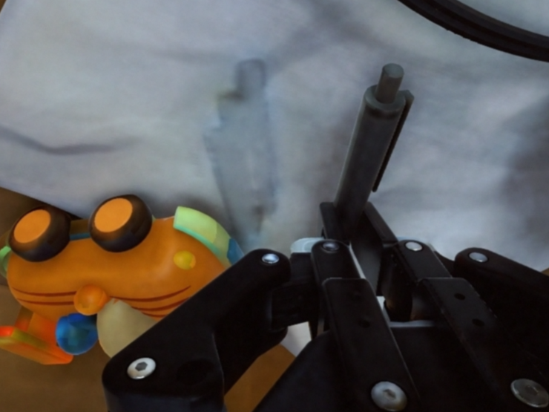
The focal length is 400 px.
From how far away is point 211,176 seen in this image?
0.594 ft

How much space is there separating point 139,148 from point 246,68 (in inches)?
2.37

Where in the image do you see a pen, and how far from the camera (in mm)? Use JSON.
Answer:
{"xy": [373, 147], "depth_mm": 122}

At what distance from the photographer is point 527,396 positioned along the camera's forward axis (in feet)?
0.22

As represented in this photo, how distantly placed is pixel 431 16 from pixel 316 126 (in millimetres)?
64

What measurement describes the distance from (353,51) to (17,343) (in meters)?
0.20

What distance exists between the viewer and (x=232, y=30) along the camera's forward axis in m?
0.12

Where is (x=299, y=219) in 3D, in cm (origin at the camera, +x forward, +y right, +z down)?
(20.6, 1.3, 0.7)

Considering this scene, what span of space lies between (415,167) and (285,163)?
0.190ft

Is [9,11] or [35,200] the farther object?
[35,200]

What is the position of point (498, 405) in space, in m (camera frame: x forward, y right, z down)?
(0.069, 0.038, 0.034)

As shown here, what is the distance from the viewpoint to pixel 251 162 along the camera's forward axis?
0.568 ft

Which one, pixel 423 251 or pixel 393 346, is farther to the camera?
pixel 423 251

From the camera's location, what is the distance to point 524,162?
17.3 cm

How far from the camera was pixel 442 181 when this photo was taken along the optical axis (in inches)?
7.29

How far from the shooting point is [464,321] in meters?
0.09

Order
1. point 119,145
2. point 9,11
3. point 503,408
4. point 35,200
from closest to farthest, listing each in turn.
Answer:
1. point 503,408
2. point 9,11
3. point 119,145
4. point 35,200

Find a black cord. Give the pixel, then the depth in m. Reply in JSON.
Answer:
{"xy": [545, 49], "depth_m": 0.109}

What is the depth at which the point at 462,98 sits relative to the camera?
0.475ft
